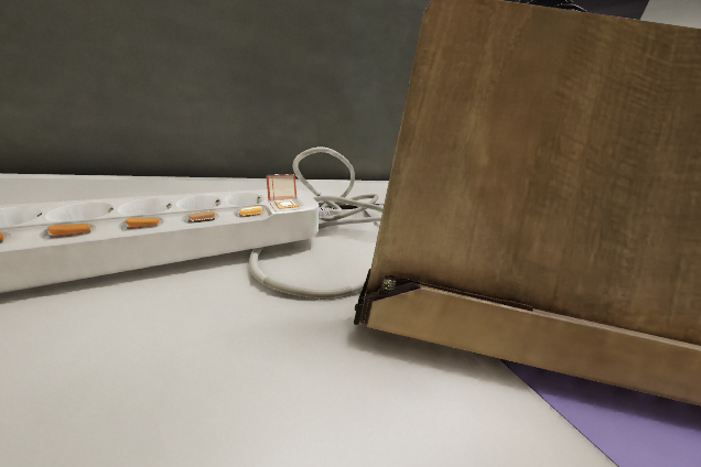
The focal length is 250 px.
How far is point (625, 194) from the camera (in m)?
0.186
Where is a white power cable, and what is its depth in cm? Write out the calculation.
Location: (333, 205)
Endpoints: (317, 147), (352, 214)
Span in pixels = √((352 − 317)² + (214 − 147)²) = 76 px
True span ≈ 11.1 cm
Distance = focal length × true span ÷ span in pixels = 250 × 11.1 ÷ 76 = 36.5 cm
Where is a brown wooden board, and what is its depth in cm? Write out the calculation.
Location: (579, 232)
Endpoints: (570, 375), (652, 22)
Span in pixels = √((652 − 570)² + (375 − 22)²) = 362 px
True span ≈ 26.2 cm
Distance = focal length × true span ÷ span in pixels = 250 × 26.2 ÷ 362 = 18.1 cm
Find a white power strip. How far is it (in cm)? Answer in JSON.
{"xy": [20, 259], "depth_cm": 17.0}
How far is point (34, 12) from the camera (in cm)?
30.9
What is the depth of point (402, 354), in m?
0.187
